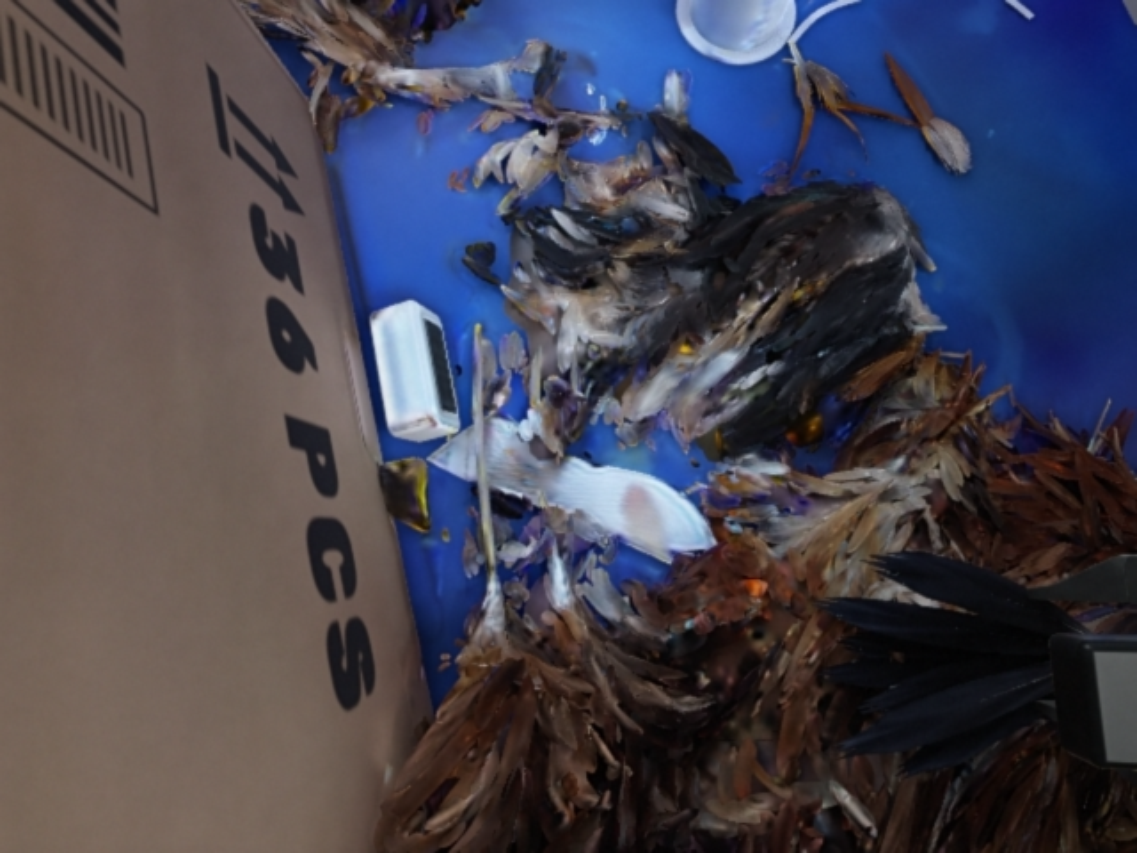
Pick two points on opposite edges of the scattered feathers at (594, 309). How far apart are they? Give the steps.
Actual size ≈ 11.2 cm
Edges: (506, 295), (660, 320)
Size in the image = √((660 - 506)² + (320 - 295)²) = 156 px
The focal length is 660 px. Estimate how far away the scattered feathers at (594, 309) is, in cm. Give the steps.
Depth = focal length · actual size / size in the image = 660 · 11.2 / 156 = 47.4 cm
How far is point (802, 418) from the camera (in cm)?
45.4
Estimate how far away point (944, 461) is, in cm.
42.0
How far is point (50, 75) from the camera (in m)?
0.224
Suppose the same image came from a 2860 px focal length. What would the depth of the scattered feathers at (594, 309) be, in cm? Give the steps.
Depth = focal length · actual size / size in the image = 2860 · 11.2 / 156 = 205.3 cm
